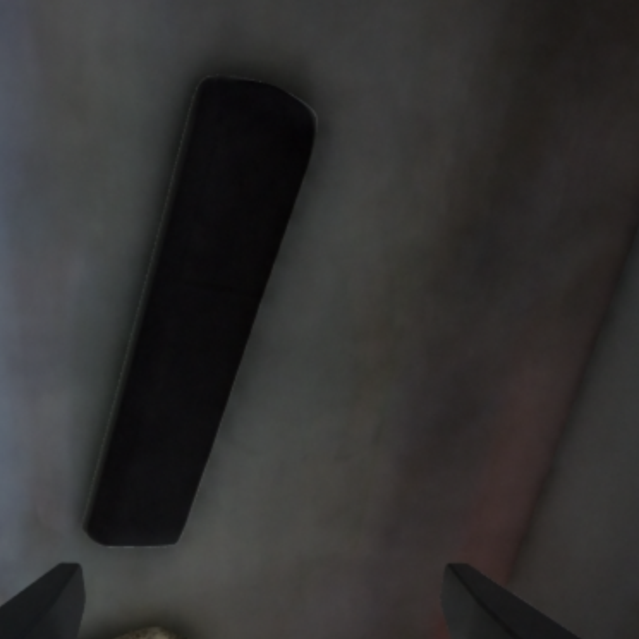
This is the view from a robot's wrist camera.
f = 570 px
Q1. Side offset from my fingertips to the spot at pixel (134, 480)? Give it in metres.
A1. 0.050 m to the left

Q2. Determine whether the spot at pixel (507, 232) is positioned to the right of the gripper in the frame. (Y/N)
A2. Y

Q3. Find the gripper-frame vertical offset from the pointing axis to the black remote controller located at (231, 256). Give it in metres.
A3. 0.033 m up

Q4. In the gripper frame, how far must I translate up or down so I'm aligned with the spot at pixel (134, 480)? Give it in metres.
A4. 0.063 m down

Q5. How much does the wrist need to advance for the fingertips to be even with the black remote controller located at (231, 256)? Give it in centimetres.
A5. approximately 12.0 cm

